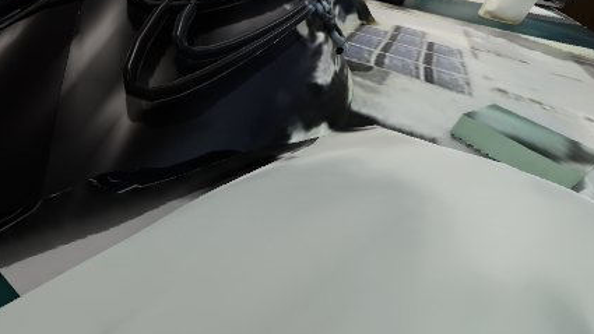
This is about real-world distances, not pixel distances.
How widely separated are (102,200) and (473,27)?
23.59 inches

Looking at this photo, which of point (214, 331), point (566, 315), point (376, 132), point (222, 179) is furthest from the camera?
point (376, 132)

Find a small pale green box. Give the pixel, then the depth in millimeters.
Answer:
[570,160], 163 millimeters

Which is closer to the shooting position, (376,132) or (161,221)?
(161,221)

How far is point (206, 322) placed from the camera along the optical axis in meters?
0.060

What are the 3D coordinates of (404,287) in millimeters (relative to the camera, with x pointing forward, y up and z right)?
(75, -30, 25)

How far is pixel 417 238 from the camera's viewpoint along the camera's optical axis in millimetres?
84

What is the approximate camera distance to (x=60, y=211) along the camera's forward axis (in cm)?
7.8

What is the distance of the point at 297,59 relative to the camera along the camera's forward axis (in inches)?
6.34

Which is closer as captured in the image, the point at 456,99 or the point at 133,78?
the point at 133,78

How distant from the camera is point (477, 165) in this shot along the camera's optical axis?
0.389 ft

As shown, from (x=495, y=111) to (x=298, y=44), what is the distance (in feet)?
0.417

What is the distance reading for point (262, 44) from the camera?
0.412 ft

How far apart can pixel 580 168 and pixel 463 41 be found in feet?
1.063

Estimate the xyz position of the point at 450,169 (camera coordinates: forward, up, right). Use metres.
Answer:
(0.110, -0.001, 0.051)

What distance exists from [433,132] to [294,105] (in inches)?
3.76

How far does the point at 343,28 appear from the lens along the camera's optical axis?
1.122ft

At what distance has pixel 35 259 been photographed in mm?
65
